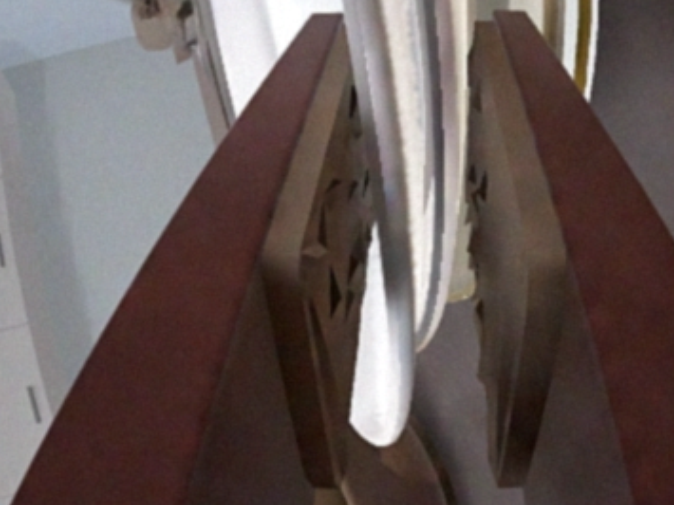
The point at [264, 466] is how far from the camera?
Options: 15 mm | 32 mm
32 mm
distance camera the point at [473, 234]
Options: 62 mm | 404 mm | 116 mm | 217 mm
62 mm
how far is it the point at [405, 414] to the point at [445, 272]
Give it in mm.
19 mm
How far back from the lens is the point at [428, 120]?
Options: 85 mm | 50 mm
85 mm
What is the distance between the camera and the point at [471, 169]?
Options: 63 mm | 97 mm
63 mm
